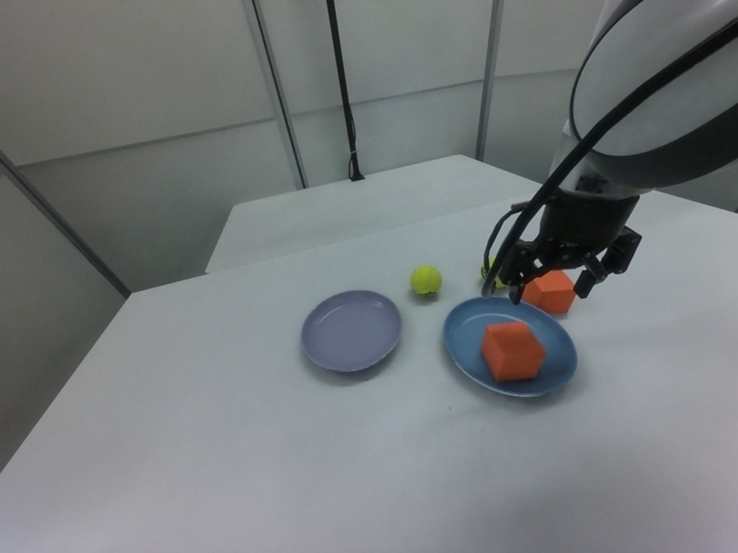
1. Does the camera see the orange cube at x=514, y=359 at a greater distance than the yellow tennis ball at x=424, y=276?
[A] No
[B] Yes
A
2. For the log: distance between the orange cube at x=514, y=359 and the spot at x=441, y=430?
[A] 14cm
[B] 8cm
A
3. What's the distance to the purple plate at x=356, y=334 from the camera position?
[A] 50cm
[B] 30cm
A
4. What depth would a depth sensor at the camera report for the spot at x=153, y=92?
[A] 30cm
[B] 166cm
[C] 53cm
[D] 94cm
D
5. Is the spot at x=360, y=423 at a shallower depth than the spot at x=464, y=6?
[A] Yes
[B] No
A
